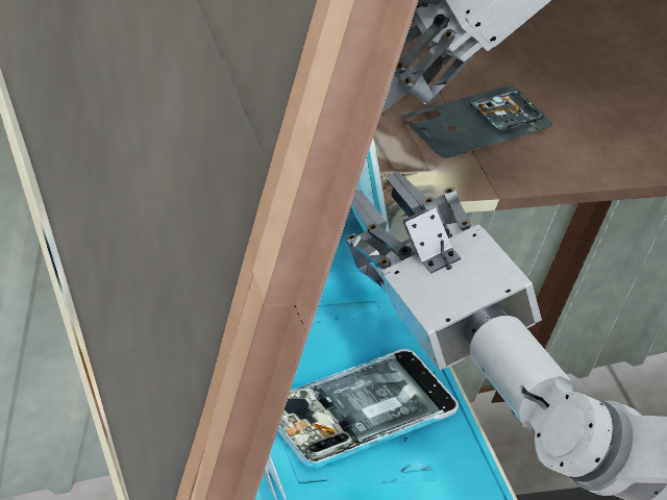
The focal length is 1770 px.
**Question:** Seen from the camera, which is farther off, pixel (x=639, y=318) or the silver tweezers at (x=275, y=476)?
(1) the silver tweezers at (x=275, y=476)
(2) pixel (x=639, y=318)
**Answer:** 2

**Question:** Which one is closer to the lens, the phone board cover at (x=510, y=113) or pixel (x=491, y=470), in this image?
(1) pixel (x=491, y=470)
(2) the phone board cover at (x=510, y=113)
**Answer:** 1

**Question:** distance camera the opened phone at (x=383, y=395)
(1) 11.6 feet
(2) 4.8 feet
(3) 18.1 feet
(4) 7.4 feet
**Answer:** 2

